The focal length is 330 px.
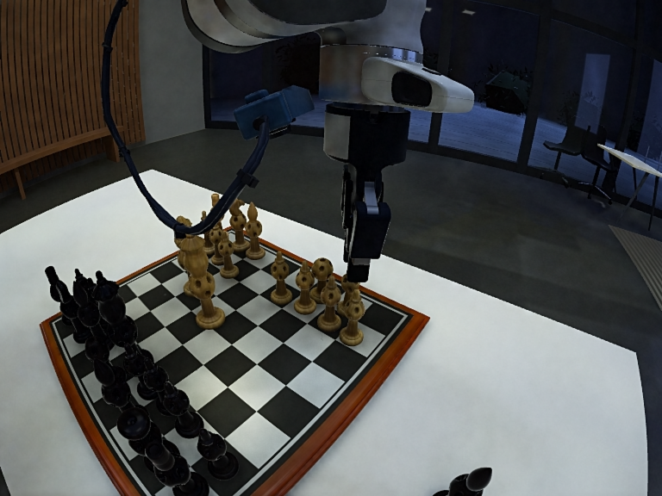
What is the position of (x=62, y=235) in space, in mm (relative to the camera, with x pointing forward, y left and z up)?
(528, 565, 26)

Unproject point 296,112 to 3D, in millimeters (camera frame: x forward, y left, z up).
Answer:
(210, 24, 93)

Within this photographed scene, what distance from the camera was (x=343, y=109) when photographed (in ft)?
0.802

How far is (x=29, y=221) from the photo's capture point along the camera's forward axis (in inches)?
22.66

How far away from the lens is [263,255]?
1.561 feet

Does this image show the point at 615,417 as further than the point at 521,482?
Yes

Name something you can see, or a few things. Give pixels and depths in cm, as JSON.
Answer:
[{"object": "black rook", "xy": [181, 480], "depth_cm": 15.8}, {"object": "tan bishop", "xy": [253, 226], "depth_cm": 44.8}]

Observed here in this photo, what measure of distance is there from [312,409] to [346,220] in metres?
0.176

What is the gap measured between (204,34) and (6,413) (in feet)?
1.467

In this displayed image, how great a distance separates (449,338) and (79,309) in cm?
41.9

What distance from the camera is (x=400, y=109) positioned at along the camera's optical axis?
252 mm

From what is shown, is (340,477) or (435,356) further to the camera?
(435,356)

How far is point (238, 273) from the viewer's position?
0.437m

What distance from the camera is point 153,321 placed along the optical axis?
1.137 ft

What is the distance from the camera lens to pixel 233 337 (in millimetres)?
340

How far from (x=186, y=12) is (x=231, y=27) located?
78 mm

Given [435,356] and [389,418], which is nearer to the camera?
[389,418]

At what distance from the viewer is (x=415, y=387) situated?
1.007 feet
